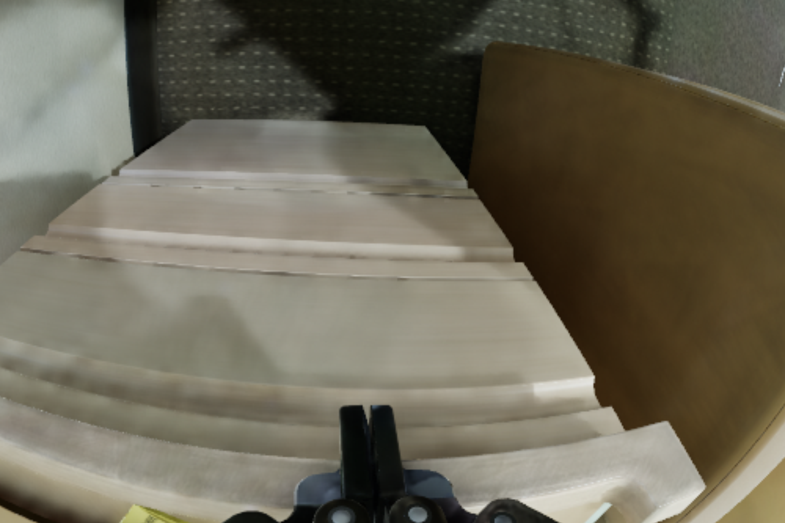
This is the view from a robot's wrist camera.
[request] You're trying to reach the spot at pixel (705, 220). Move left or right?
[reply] Right
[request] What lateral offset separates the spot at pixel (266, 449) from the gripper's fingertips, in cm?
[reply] Left 3.7 cm
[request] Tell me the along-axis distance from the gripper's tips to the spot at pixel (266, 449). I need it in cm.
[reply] 2.0 cm
